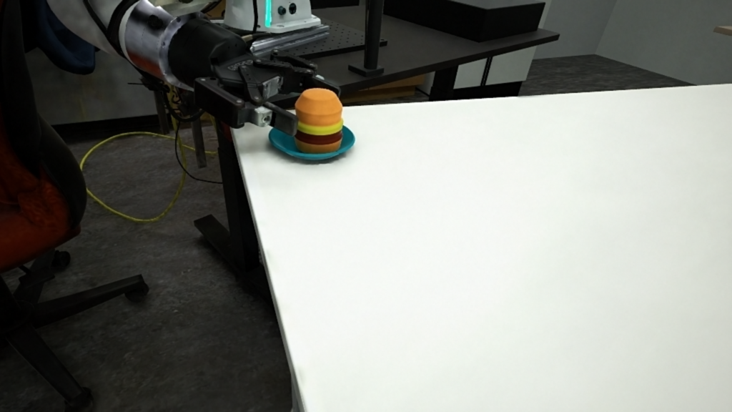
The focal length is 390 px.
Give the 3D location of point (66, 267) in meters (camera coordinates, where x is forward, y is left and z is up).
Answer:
(1.311, 0.993, -0.203)

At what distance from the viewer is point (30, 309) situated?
101.9 cm

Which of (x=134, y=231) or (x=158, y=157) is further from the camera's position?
(x=158, y=157)

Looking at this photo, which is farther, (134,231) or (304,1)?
(134,231)

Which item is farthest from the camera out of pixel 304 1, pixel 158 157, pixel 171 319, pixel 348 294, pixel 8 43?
pixel 158 157

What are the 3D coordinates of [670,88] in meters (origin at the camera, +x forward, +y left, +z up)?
(0.778, -0.599, 0.232)

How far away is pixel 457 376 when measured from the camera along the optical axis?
233mm

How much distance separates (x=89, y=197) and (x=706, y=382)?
75.99 inches

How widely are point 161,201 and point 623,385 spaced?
1.73 meters

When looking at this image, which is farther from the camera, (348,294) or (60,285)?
(60,285)

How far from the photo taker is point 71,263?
132.5cm

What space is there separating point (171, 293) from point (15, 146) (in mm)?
696

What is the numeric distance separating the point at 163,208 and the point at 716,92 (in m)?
1.74

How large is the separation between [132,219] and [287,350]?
1.49 m

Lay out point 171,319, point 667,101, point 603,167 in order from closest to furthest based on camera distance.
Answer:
point 603,167 < point 667,101 < point 171,319

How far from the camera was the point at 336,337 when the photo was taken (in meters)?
0.25

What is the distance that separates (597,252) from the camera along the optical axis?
33.9 centimetres

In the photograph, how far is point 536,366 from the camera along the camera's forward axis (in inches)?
9.58

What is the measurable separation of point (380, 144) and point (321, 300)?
244 mm

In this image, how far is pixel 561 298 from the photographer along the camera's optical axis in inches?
11.49

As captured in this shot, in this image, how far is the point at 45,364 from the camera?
933mm

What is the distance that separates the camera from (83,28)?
0.44 metres

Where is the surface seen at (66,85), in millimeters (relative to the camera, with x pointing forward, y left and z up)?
(1791, 1360, 546)
